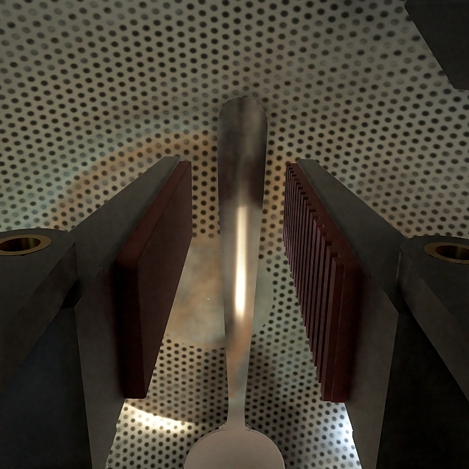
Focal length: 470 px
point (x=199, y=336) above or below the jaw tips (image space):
below
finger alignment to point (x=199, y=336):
left 0.016 meters and down 0.071 meters
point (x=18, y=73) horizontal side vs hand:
left
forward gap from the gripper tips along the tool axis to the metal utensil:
0.025 meters
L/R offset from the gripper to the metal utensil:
right 0.003 meters
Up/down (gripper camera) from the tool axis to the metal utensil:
up
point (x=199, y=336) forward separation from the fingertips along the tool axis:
0.047 meters
